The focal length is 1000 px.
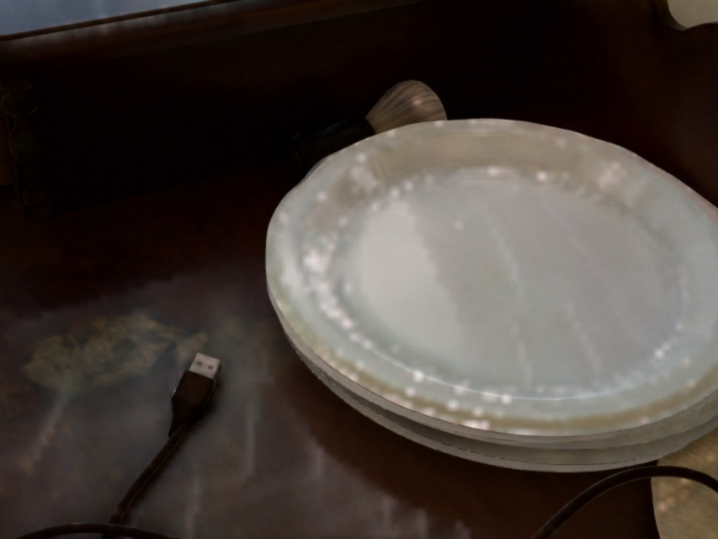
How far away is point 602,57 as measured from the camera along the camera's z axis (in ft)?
2.11

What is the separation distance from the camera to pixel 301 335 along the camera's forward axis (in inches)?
18.51

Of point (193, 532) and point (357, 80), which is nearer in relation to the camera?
point (193, 532)

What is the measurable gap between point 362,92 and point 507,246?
16.3 centimetres

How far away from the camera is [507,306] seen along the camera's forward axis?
1.677 ft

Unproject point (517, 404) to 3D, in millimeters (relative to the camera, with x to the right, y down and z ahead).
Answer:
(69, 59, 434)

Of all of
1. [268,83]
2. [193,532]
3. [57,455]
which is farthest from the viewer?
[268,83]

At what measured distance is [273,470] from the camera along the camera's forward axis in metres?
0.45

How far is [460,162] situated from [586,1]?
0.14 metres

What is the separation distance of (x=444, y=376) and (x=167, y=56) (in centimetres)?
24.8

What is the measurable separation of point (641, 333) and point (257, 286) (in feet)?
0.67

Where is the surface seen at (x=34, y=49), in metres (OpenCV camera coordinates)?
(-0.170, -0.115, 0.518)

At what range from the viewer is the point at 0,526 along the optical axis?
42.0 cm

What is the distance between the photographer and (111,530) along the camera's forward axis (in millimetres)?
407

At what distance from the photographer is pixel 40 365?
497 mm

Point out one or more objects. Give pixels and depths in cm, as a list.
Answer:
- plate (581, 320): 50.5 cm
- black cable (195, 406): 47.0 cm

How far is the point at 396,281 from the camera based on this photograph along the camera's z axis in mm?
525

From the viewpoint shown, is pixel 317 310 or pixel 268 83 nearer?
pixel 317 310
